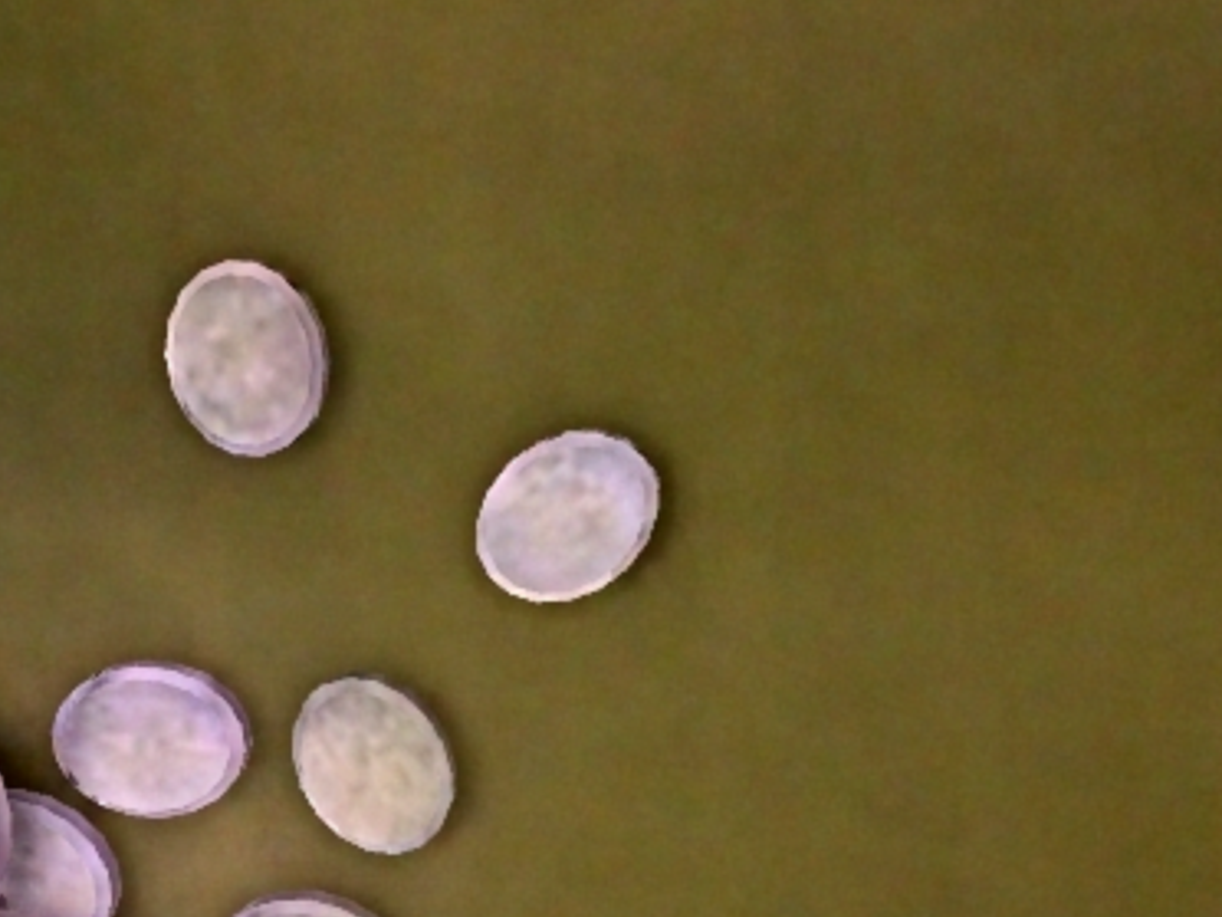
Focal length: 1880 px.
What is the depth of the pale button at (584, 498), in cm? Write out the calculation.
Physical size ≈ 1.3 cm
Endpoints: (499, 584), (636, 447)
Apparent size = √((636 − 499)² + (584 − 447)²) = 194 px
Depth = focal length × physical size ÷ apparent size = 1880 × 1.3 ÷ 194 = 12.6 cm
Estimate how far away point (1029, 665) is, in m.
0.12
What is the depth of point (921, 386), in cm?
12.3
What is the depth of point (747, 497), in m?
0.12
